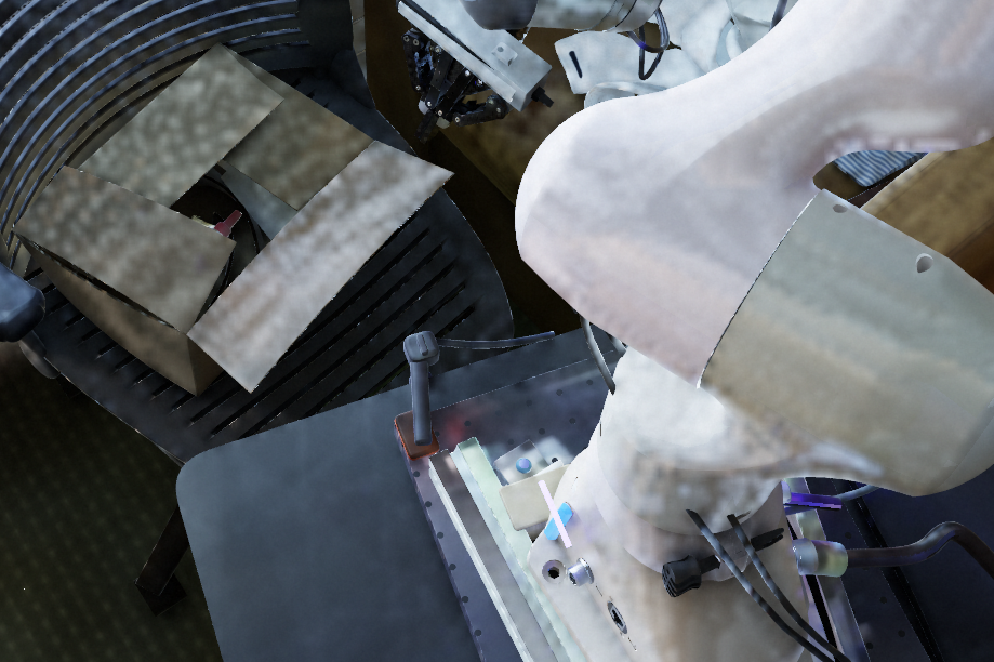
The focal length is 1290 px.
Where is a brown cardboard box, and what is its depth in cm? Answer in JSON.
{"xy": [138, 229], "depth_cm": 126.0}
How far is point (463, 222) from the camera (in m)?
1.431
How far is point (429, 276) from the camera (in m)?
1.405
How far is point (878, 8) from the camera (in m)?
0.560
